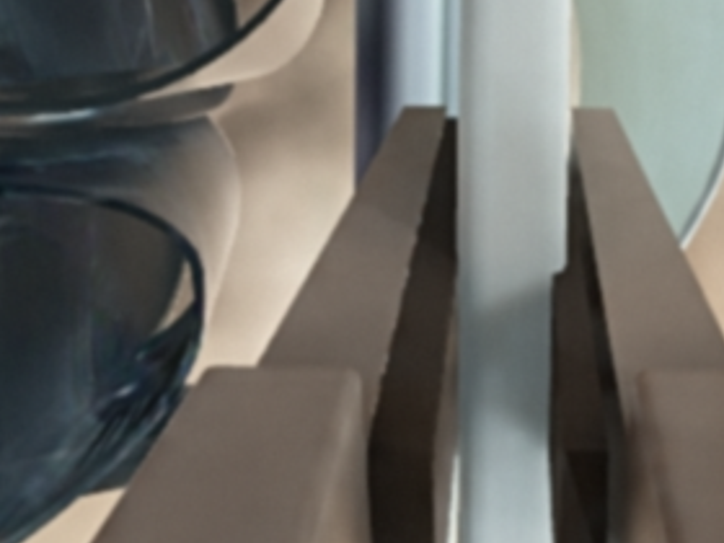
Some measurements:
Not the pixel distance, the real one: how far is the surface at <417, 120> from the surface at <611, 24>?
I'd say 185 millimetres.
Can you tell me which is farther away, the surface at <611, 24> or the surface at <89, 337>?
That would be the surface at <89, 337>.
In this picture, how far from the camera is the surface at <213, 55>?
It's about 217 millimetres away.
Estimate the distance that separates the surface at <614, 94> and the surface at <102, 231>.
About 174 millimetres apart.
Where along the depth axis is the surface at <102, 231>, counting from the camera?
Its depth is about 302 millimetres.
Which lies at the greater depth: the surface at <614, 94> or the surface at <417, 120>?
Probably the surface at <614, 94>.
